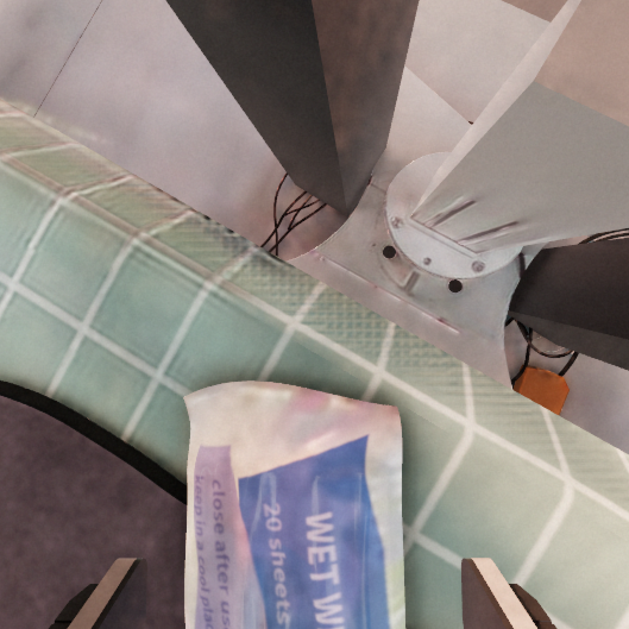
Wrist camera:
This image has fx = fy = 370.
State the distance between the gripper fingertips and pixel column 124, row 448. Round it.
3 inches

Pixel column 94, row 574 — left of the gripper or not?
Yep

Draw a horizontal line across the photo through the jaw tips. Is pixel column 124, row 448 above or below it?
Above

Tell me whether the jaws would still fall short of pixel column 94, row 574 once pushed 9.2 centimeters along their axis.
Nope

